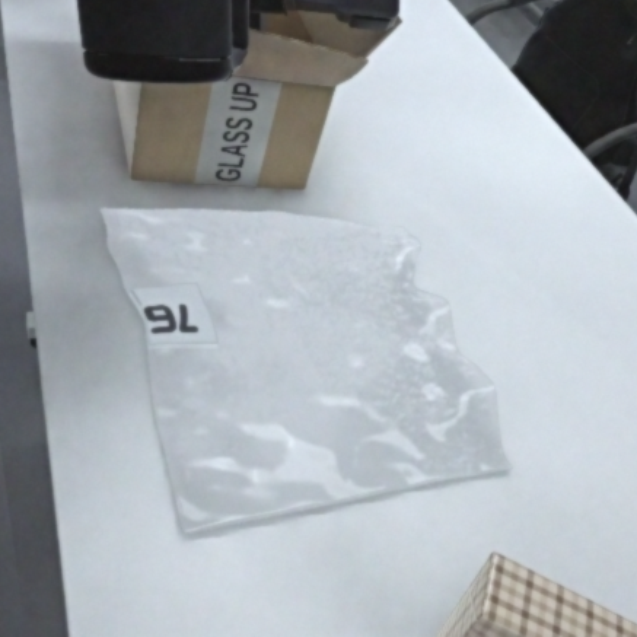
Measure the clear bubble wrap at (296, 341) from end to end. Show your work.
Real size ≈ 22.1 cm
Edge pixels: (148, 371), (450, 310)
Apparent size = √((450 - 148)² + (371 - 310)²) = 308 px
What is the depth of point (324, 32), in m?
0.609
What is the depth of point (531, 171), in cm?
80.3
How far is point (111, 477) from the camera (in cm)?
38.9
